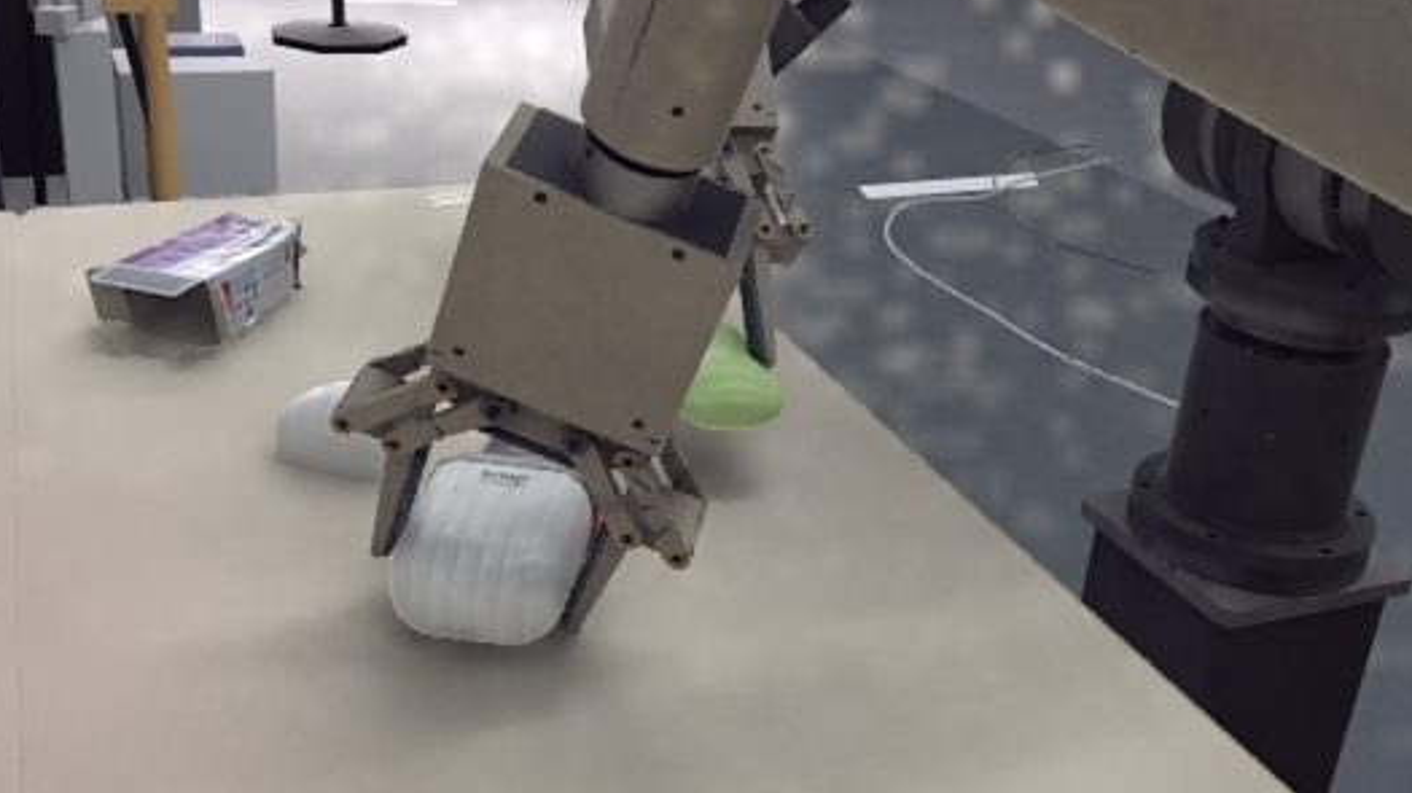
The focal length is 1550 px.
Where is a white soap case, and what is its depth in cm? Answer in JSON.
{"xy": [466, 520], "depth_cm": 56.7}
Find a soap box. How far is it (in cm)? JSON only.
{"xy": [235, 259], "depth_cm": 81.1}
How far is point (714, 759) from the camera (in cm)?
51.7
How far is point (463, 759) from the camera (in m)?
0.508
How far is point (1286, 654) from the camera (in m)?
0.865
